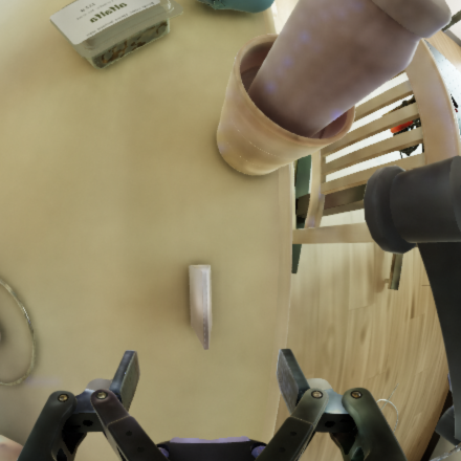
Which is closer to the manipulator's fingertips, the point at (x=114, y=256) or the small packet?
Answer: the small packet
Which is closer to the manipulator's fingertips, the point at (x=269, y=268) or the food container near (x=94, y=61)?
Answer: the point at (x=269, y=268)
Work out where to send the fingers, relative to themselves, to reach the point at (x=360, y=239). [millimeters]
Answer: right by 259mm / up by 25mm / forward by 238mm
